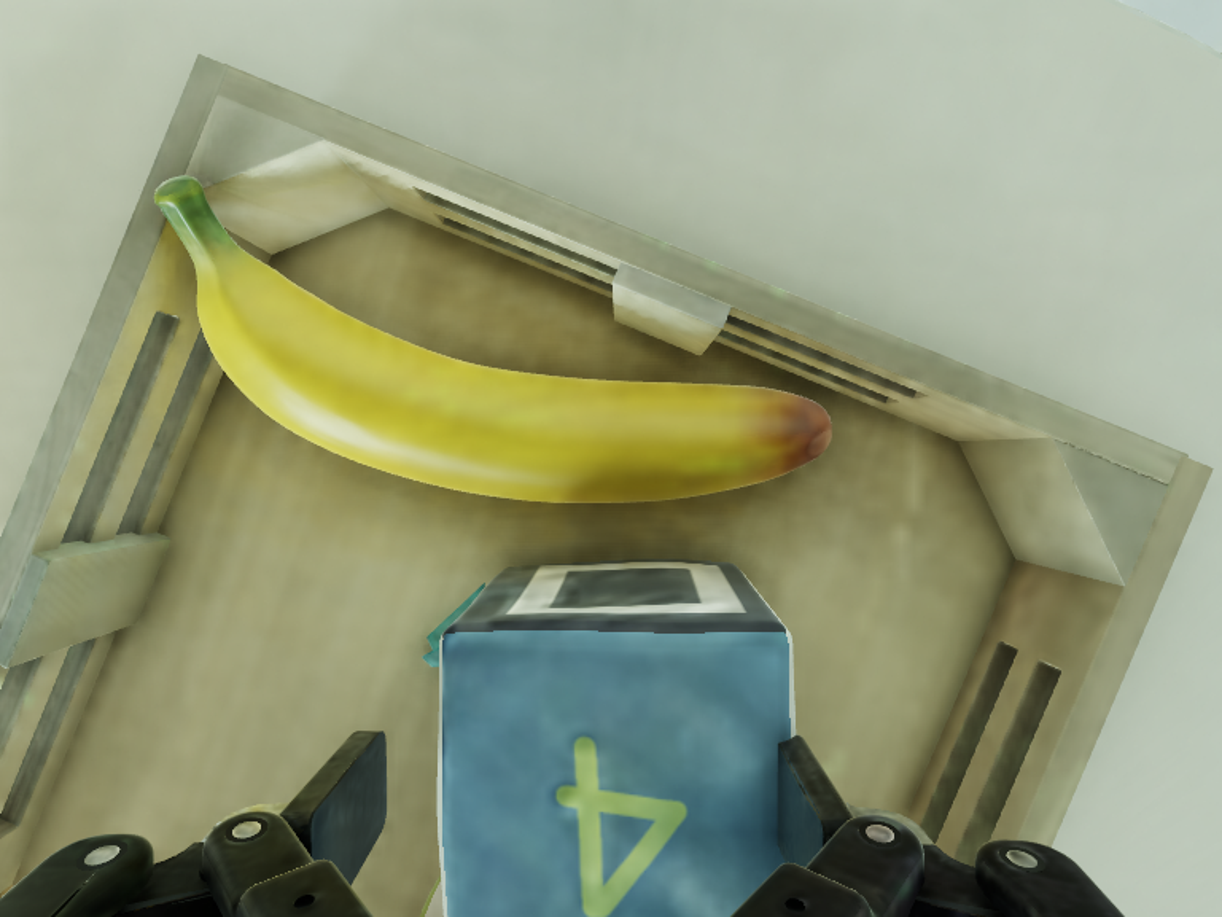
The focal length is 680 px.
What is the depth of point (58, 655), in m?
0.20
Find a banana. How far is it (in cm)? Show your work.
Pixel: (688, 454)
Endpoints: (197, 291), (740, 487)
Span in pixels = sqrt((740 - 197)^2 + (487 - 291)^2) = 577 px
Actual span: about 15.3 cm
Depth = focal length * actual span / span in pixels = 680 * 15.3 / 577 = 18.0 cm
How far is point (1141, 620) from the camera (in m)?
0.17
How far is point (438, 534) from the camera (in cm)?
22.5
